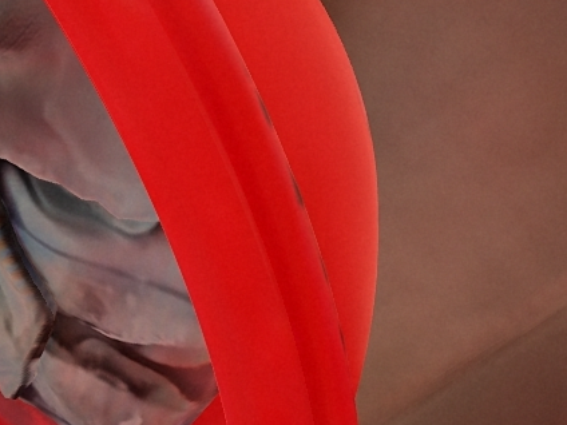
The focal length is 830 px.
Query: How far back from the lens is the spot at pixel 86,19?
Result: 12.1 centimetres
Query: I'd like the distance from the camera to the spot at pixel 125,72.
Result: 12.1 centimetres
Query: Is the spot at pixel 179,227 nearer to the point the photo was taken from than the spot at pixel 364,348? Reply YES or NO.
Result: YES
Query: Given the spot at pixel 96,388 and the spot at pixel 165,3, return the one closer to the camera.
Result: the spot at pixel 165,3
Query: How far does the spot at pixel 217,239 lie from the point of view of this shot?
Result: 12.6 centimetres
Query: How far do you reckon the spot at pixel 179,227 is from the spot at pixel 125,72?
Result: 2.5 centimetres
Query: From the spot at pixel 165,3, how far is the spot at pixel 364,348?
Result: 13.5 centimetres
